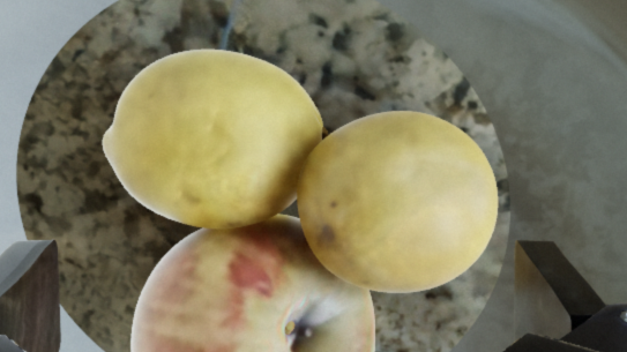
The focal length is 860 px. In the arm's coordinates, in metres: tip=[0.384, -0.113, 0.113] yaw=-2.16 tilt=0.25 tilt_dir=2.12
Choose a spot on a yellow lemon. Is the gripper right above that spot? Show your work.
Yellow lemon: at (397, 170)
Going straight down, the gripper lands at: (341, 65)
Gap right in the picture ≈ 0.021 m
Gap up in the picture ≈ -0.013 m
Picture right, in the arm's axes = (cos(yaw), sin(yaw)) = (cos(-2.16), sin(-2.16)) = (-0.556, -0.831)
Picture up, in the arm's axes = (-sin(yaw), cos(yaw)) = (0.831, -0.556)
Move = gap right * picture right + gap up * picture up = 0.021 * (-0.556, -0.831) + (-0.013) * (0.831, -0.556) = (-0.022, -0.010) m
New position = tip + move = (0.384, -0.113) + (-0.022, -0.010) = (0.362, -0.123) m
Distance to move = sqrt((-0.022)^2 + (-0.010)^2) = 0.024 m
Lined up (within 0.02 m)? 0.024 >= 0.02, so no
